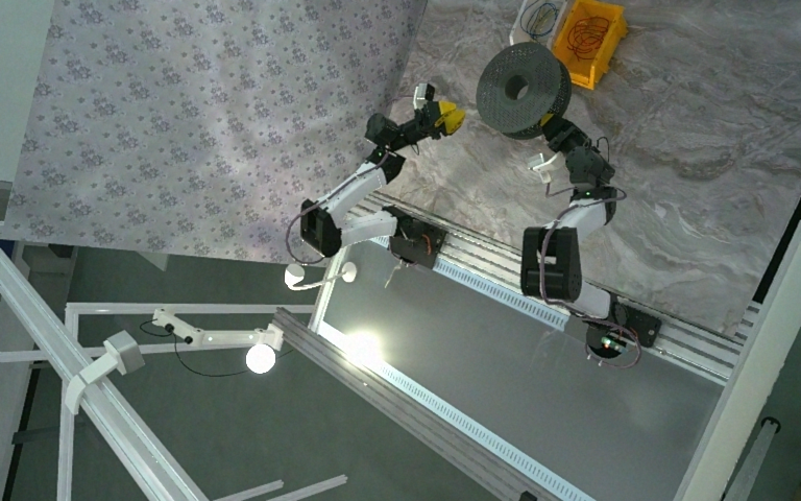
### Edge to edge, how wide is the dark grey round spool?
19 cm.

